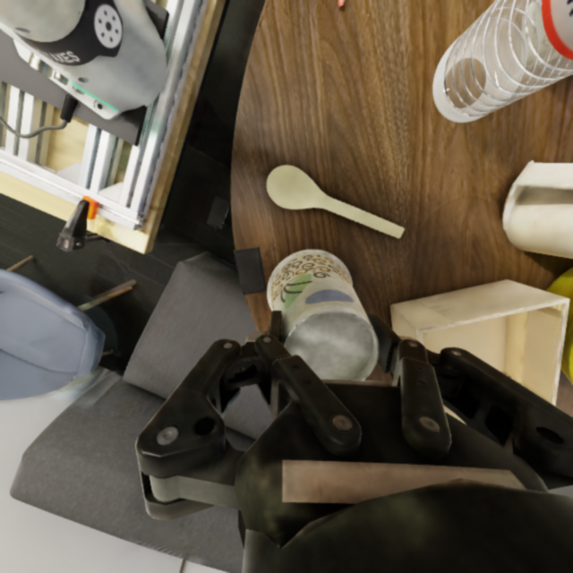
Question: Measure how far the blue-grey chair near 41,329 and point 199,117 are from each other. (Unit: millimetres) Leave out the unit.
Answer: 1167

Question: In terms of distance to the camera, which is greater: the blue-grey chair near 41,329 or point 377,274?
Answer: blue-grey chair near 41,329

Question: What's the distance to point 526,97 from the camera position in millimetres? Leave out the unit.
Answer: 212

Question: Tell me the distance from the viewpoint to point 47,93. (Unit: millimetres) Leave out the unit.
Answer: 379

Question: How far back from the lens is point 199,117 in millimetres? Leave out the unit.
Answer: 499

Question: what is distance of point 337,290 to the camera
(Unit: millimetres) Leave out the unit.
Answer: 156

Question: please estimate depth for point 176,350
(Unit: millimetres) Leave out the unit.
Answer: 1035

